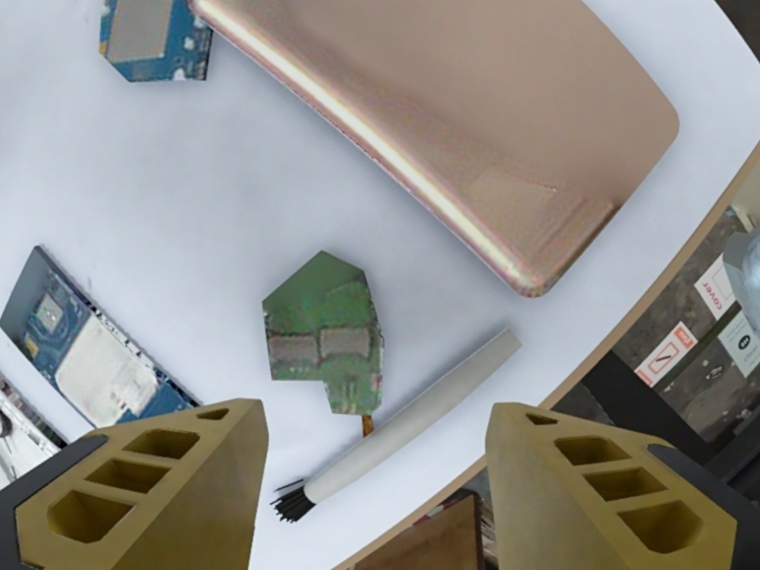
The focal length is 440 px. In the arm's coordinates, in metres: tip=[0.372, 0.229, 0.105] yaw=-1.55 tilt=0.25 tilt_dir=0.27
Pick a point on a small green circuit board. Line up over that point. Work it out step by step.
Small green circuit board: pixel (327, 318)
Going straight down, the gripper lands at: (389, 336)
Error right in the image ≈ -0.019 m
Error up in the image ≈ 0.007 m
Image right, in the arm's axes = (cos(yaw), sin(yaw)) = (cos(-1.55), sin(-1.55)) = (0.021, -1.000)
Image up, in the arm's axes = (-sin(yaw), cos(yaw)) = (1.000, 0.021)
Move = error right · image right + error up · image up = -0.019 · (0.021, -1.000) + 0.007 · (1.000, 0.021) = (0.007, 0.019) m
Target = tip + move = (0.372, 0.229) + (0.007, 0.019) = (0.379, 0.248) m
Length of the move = √(0.007² + 0.019²) = 0.02025 m
Lined up before moving (within 0.02 m)? 0.02025 ≥ 0.02, so no
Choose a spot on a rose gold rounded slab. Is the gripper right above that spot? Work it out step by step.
Rose gold rounded slab: pixel (434, 85)
Going straight down, the gripper lands at: (389, 336)
Error right in the image ≈ 0.013 m
Error up in the image ≈ 0.080 m
Image right, in the arm's axes = (cos(yaw), sin(yaw)) = (cos(-1.55), sin(-1.55)) = (0.021, -1.000)
Image up, in the arm's axes = (-sin(yaw), cos(yaw)) = (1.000, 0.021)
Move = error right · image right + error up · image up = 0.013 · (0.021, -1.000) + 0.080 · (1.000, 0.021) = (0.080, -0.011) m
Target = tip + move = (0.372, 0.229) + (0.080, -0.011) = (0.452, 0.218) m
Length of the move = √(0.080² + (-0.011)²) = 0.081 m
Lined up (within 0.02 m)? 0.081 ≥ 0.02, so no
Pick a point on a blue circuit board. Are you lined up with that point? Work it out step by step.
Blue circuit board: pixel (126, 384)
Going straight down, the gripper lands at: (389, 336)
Error right in the image ≈ -0.096 m
Error up in the image ≈ -0.021 m
Image right, in the arm's axes = (cos(yaw), sin(yaw)) = (cos(-1.55), sin(-1.55)) = (0.021, -1.000)
Image up, in the arm's axes = (-sin(yaw), cos(yaw)) = (1.000, 0.021)
Move = error right · image right + error up · image up = -0.096 · (0.021, -1.000) + (-0.021) · (1.000, 0.021) = (-0.023, 0.096) m
Target = tip + move = (0.372, 0.229) + (-0.023, 0.096) = (0.349, 0.325) m
Length of the move = √((-0.023)² + 0.096²) = 0.099 m
Lined up (within 0.02 m)? 0.099 ≥ 0.02, so no
